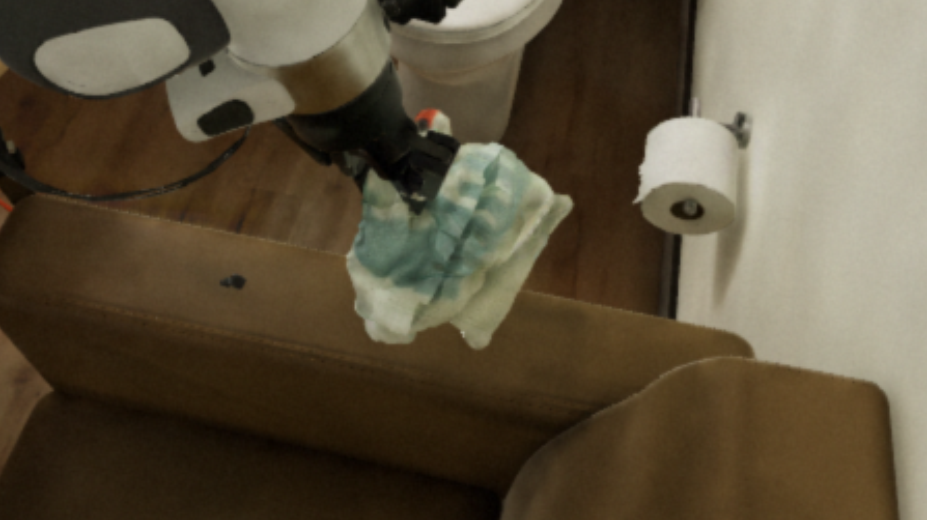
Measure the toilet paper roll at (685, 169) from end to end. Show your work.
True span ≈ 15.0 cm
Opposite edges: (683, 233), (687, 118)
Apparent span = √((687 − 683)² + (233 − 118)²) = 115 px
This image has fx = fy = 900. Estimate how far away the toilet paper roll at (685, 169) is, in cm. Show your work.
Depth = focal length × true span / apparent span = 900 × 15.0 / 115 = 117.4 cm
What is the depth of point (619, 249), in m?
1.642
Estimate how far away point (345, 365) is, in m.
0.762
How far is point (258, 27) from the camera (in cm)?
44.6
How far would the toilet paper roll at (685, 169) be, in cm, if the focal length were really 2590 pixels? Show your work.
Depth = focal length × true span / apparent span = 2590 × 15.0 / 115 = 337.8 cm
